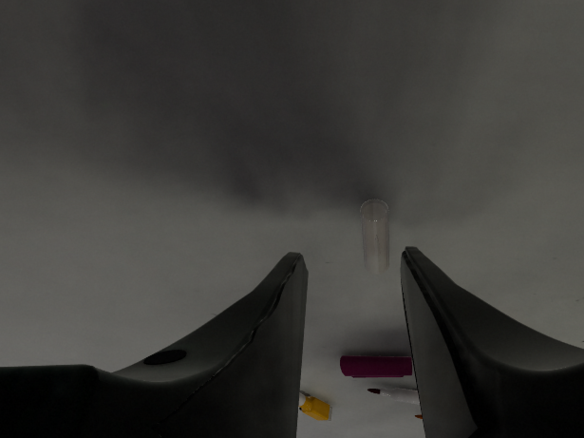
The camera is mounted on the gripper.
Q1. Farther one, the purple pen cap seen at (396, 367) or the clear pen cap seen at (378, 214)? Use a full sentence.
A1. In terms of distance to the camera, between the purple pen cap seen at (396, 367) and the clear pen cap seen at (378, 214) the larger belongs to the purple pen cap.

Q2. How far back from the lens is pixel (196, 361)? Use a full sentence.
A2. Pixel (196, 361) lies at roughly 7.2 cm from the camera.

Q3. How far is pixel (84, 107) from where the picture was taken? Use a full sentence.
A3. The distance from the camera to pixel (84, 107) comes out to 13.9 cm.

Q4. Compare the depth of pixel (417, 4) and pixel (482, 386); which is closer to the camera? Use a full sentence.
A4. Of pixel (417, 4) and pixel (482, 386), the lower depth value goes to pixel (482, 386).

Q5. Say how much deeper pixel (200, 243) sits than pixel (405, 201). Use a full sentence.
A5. The depth offset of pixel (200, 243) relative to pixel (405, 201) is 4.3 cm.

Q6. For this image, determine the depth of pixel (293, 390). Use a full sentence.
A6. From the lens, pixel (293, 390) is about 12.1 cm away.

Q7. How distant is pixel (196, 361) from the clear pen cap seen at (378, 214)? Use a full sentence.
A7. Taking depth into account, the clear pen cap seen at (378, 214) and pixel (196, 361) are 8.7 cm apart.

